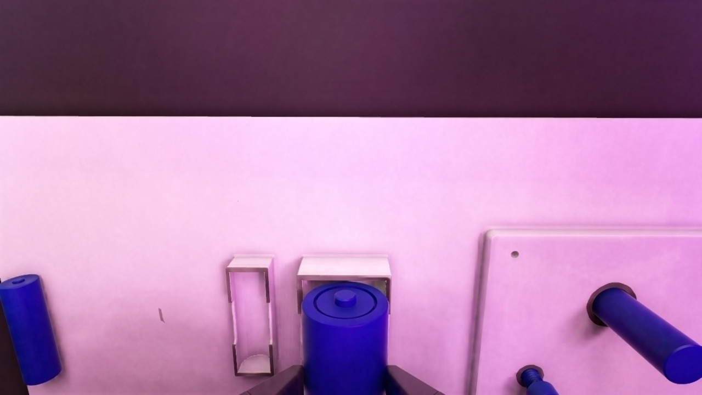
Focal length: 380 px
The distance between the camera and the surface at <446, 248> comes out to 0.175 m.
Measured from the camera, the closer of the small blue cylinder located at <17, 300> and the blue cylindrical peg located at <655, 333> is the blue cylindrical peg.
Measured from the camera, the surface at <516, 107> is 0.166 m away.
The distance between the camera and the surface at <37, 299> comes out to 0.173 m.
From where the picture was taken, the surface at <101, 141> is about 0.163 m away.
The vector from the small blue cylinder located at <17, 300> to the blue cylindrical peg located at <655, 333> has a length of 0.257 m.
